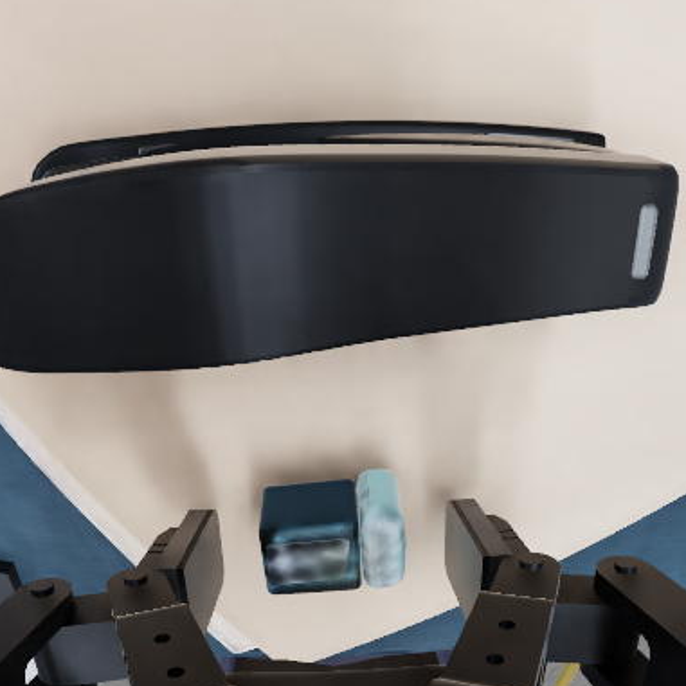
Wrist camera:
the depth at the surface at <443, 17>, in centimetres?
around 10.4 cm
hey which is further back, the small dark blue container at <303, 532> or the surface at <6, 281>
the small dark blue container at <303, 532>
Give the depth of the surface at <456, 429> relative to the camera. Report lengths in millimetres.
around 146 mm
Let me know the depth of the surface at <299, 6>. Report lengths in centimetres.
around 10.2 cm
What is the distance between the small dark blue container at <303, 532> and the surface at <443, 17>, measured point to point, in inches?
around 4.7 in
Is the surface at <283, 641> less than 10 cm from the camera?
no
